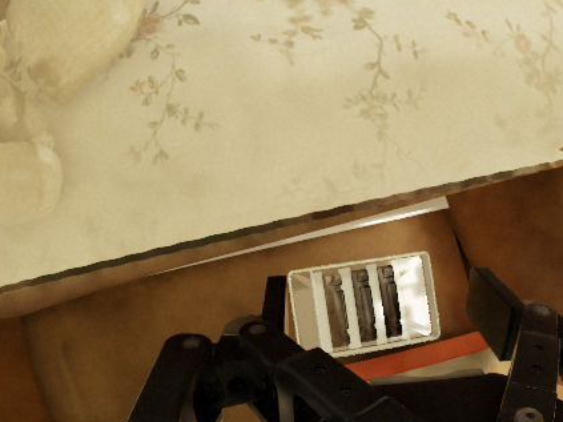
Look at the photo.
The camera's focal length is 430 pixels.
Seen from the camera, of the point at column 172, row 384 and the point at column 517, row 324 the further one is the point at column 517, row 324.
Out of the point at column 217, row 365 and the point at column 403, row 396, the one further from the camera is the point at column 217, row 365.
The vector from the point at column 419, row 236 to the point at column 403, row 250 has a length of 0.5 inches.
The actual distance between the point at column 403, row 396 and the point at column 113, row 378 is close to 6.8 inches.
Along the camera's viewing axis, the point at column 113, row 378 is 8.0 inches out.
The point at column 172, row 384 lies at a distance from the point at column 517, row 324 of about 4.3 inches.
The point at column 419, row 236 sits 8.5 inches from the camera.
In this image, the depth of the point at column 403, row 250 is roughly 8.5 inches.
